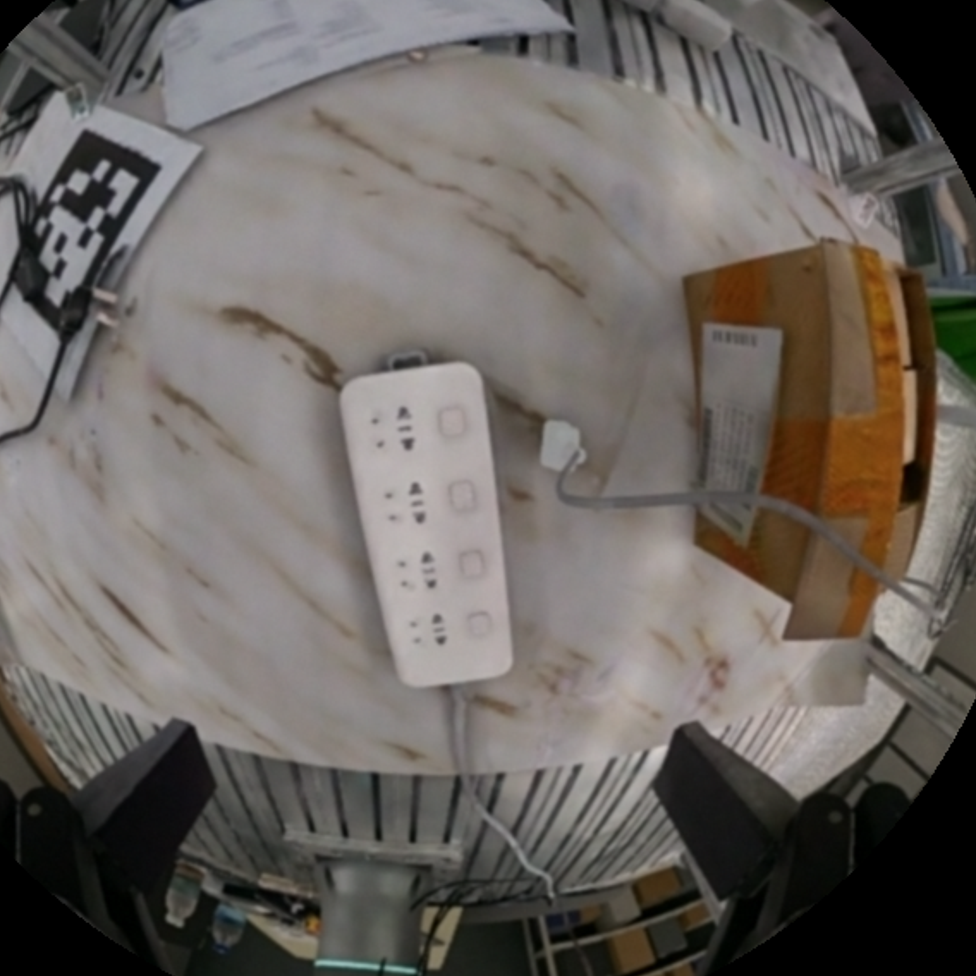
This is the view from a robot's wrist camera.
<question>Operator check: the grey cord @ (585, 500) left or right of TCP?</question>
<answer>right</answer>
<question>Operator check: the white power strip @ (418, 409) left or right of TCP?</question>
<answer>left</answer>
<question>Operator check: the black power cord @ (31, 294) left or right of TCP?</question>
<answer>left</answer>
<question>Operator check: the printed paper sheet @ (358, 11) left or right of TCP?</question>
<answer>left</answer>
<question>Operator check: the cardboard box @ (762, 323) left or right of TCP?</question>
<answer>right</answer>
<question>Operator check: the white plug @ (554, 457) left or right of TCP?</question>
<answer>right</answer>
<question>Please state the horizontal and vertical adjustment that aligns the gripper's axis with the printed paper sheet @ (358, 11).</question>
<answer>left: 6.4 cm, up: 40.8 cm</answer>
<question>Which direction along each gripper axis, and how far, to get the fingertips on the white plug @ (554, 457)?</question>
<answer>right: 6.2 cm, up: 5.6 cm, forward: 13.5 cm</answer>
